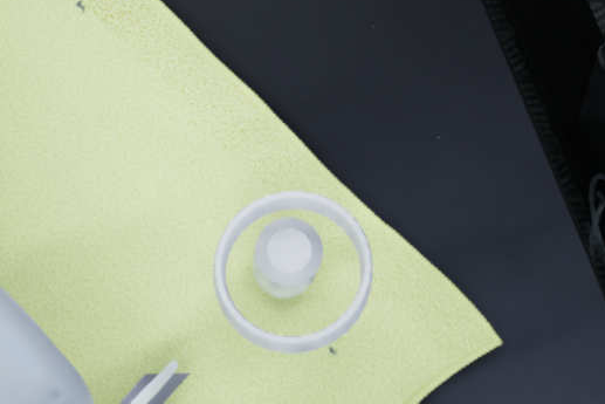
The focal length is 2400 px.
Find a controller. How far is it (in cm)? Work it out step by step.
Pixel: (308, 341)
Edge pixels: (293, 190), (293, 353)
Span in pixels = 353 - 190 = 163 px
Real span ≈ 8.6 cm
Distance = focal length × real span / span in pixels = 2400 × 8.6 / 163 = 126.6 cm
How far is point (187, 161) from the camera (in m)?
1.39
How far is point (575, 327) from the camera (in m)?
1.36
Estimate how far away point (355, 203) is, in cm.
138.3
